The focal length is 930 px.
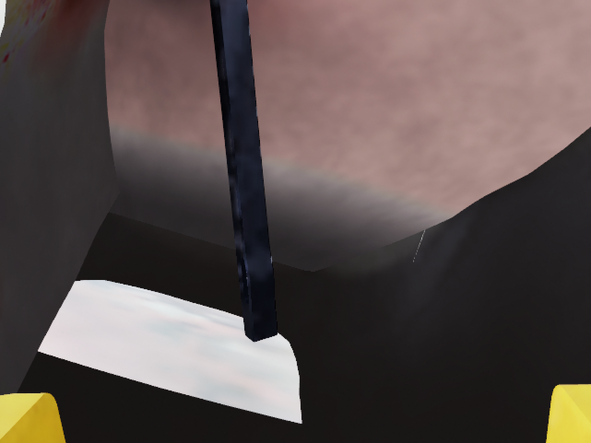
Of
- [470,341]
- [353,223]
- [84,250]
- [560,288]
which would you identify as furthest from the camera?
[353,223]

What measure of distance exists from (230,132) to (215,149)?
83mm

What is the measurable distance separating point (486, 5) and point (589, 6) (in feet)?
0.12

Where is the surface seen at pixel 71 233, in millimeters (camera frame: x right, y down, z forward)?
(-92, 5, 387)

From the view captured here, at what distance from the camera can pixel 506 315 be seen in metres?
0.34

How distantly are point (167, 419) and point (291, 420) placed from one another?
0.05 metres

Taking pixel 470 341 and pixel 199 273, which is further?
pixel 199 273

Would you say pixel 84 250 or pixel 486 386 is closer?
pixel 486 386

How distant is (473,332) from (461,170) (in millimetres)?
81

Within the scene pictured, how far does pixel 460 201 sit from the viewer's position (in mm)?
419

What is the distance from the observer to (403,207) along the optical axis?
1.422 feet

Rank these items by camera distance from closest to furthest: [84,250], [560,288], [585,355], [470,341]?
[585,355] < [560,288] < [470,341] < [84,250]

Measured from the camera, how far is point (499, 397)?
31.9cm

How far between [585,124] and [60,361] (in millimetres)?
225

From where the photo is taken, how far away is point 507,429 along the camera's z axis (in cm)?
30.7

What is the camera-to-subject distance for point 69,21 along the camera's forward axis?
1.116 feet

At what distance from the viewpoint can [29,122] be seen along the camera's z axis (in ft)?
1.07

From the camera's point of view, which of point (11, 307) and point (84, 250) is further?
point (84, 250)

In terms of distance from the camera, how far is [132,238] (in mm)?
464

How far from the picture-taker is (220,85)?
342mm

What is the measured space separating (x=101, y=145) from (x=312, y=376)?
138mm

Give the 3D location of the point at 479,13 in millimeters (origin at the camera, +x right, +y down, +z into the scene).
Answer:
(66, -75, 335)

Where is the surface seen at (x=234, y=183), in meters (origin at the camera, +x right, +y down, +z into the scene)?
(-0.023, -0.014, 0.354)
